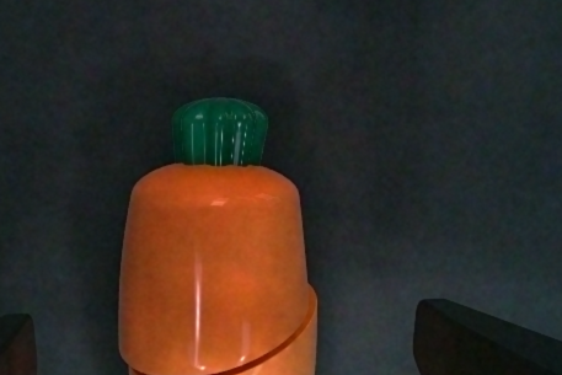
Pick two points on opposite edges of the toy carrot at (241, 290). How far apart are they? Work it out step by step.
Physical size ≈ 3.5 cm
Edge pixels: (119, 290), (313, 290)
Apparent size = 313 − 119 = 194 px
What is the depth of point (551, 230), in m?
0.147
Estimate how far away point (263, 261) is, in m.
0.110
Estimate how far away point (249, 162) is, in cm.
11.9
